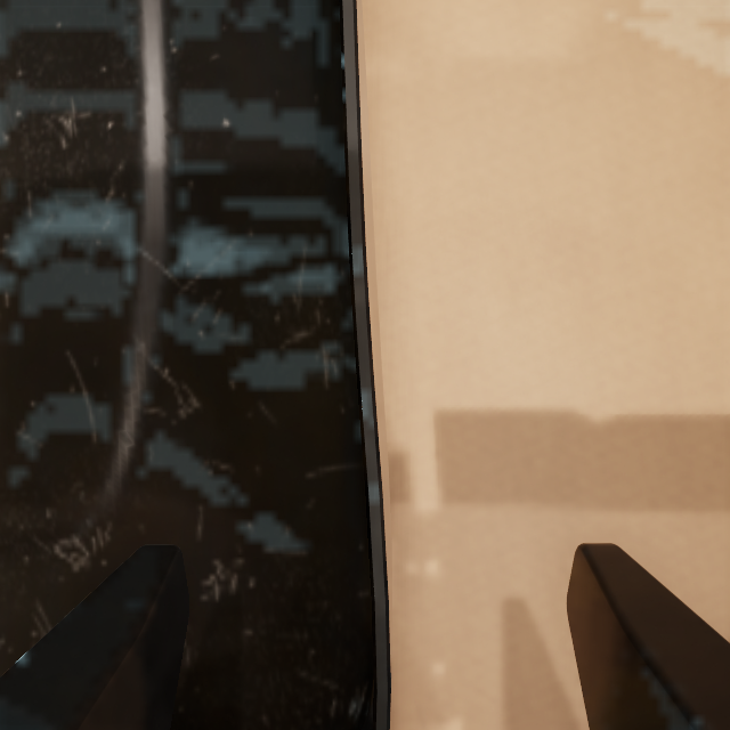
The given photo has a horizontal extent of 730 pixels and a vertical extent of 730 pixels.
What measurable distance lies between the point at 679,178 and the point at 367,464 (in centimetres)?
8.4

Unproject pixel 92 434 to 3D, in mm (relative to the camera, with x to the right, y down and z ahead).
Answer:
(-47, 12, 124)

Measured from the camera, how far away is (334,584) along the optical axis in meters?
0.113

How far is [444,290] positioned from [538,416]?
0.092ft

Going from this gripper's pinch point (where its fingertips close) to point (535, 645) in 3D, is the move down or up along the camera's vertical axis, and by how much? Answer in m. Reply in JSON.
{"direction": "down", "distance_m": 0.024}

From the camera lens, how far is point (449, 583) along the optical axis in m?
0.125

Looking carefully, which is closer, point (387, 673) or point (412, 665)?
point (387, 673)

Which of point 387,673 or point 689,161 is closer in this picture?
point 387,673

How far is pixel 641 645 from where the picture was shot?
0.062 m

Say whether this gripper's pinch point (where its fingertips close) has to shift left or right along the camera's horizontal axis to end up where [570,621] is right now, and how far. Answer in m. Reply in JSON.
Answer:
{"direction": "right", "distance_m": 0.022}

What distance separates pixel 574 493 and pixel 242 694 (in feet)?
0.214

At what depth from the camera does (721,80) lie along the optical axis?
4.98 inches

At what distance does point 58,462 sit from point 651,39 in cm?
12.9

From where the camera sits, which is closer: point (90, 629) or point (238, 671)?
point (90, 629)

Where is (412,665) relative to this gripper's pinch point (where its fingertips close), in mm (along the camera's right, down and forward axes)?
(7, 28, 43)

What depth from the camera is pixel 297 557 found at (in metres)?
0.115

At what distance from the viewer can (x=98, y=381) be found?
0.407 ft

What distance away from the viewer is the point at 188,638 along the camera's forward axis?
0.119m

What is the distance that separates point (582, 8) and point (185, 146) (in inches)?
2.94

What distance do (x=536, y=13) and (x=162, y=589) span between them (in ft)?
0.375

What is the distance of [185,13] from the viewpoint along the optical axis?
12.5 centimetres

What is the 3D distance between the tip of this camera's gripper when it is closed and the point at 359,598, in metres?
0.032

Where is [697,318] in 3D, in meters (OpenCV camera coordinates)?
(0.059, -0.008, 0.126)

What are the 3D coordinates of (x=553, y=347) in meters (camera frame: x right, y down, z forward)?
(0.033, -0.003, 0.126)

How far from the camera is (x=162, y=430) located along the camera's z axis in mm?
123
